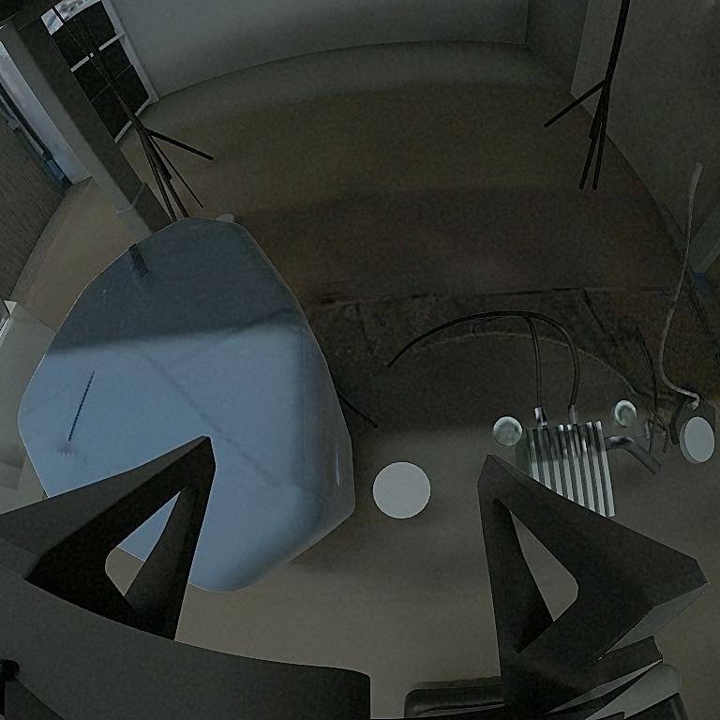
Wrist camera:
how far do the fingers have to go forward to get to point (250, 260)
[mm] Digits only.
267
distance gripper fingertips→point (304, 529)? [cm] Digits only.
16.9
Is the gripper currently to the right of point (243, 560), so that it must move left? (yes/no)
Yes
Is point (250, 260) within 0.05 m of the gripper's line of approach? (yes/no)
No
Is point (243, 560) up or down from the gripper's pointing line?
down
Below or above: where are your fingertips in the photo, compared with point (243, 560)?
Above
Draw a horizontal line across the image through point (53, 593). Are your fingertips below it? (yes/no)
No
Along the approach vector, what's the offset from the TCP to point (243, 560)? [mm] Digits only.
57
